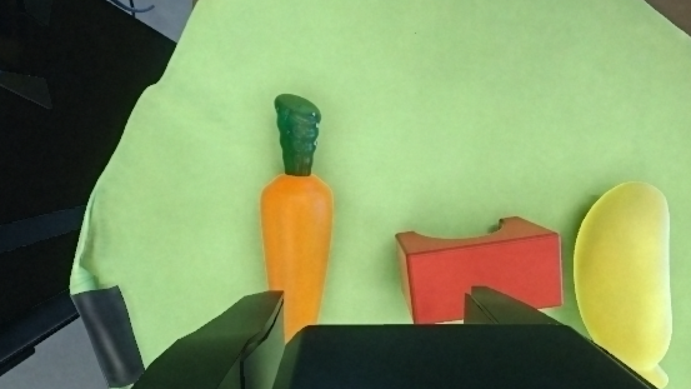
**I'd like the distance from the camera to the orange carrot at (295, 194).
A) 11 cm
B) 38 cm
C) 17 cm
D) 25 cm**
A)

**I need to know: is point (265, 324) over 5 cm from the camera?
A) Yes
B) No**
A)

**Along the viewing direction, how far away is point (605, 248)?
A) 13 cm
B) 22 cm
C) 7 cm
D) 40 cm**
A)

